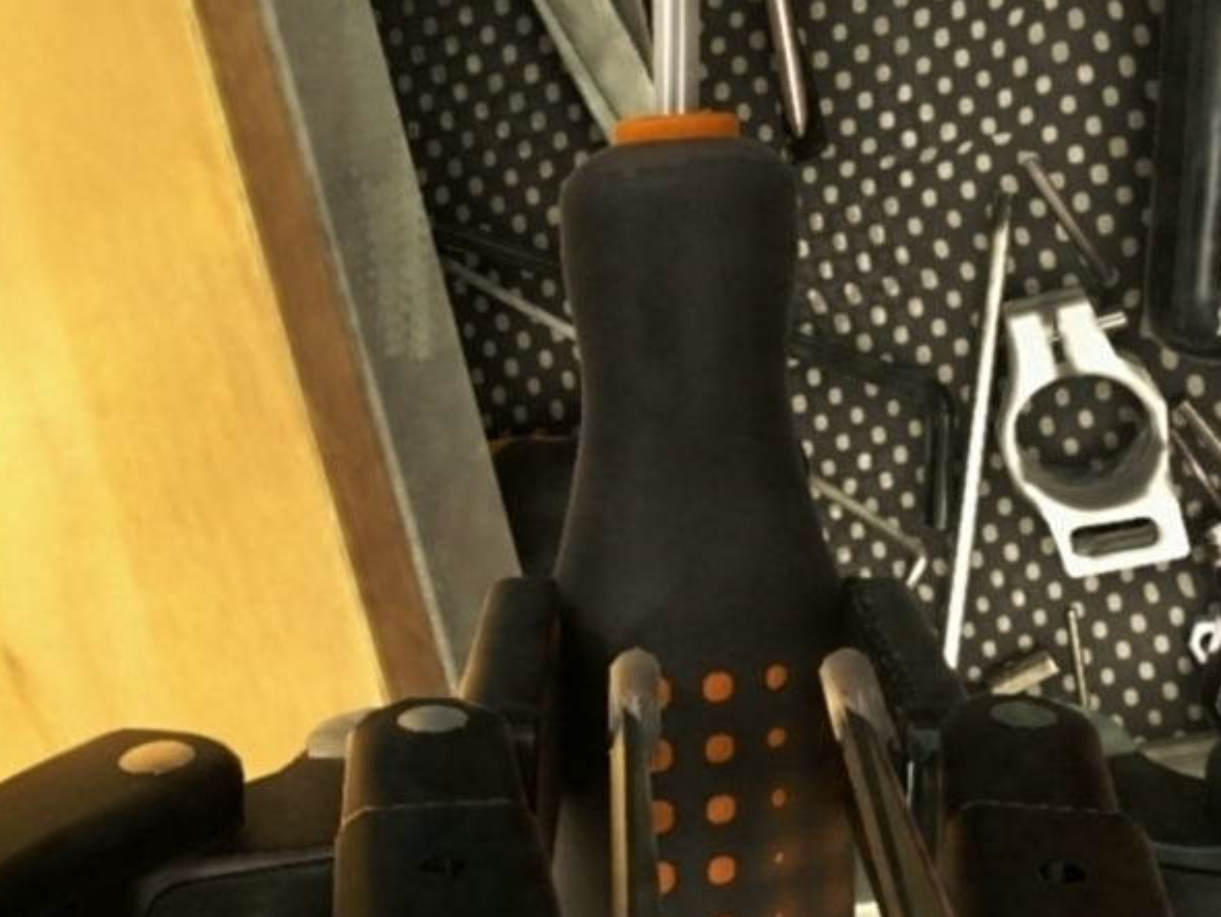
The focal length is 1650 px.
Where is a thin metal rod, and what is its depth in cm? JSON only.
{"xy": [955, 570], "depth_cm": 32.0}
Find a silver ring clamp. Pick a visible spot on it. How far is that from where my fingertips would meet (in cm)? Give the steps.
Where the fingertips would meet: at (697, 665), depth: about 16.8 cm
Silver ring clamp: at (1089, 504), depth: about 30.6 cm
Ahead = object depth - fingertip depth = 30.6 - 16.8 = 13.8 cm
Right of the fingertips: about 7.8 cm
Down from the fingertips: about -0.6 cm
Straight-line distance = sqrt(ahead^2 + right^2 + down^2) = sqrt(13.8^2 + 7.8^2 + (-0.6)^2) = 15.9 cm
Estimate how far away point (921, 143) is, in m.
0.31
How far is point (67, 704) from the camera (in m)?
0.23
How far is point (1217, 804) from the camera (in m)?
0.12
